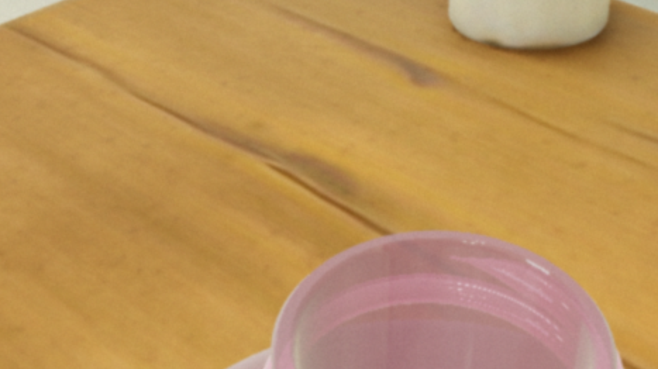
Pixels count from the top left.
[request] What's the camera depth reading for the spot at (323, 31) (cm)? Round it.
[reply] 51 cm.
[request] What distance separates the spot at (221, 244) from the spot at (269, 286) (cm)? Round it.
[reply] 3 cm.
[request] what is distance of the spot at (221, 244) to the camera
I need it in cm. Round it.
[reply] 38 cm.
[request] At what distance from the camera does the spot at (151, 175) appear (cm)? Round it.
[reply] 41 cm.
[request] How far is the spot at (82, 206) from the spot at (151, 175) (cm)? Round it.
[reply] 3 cm.
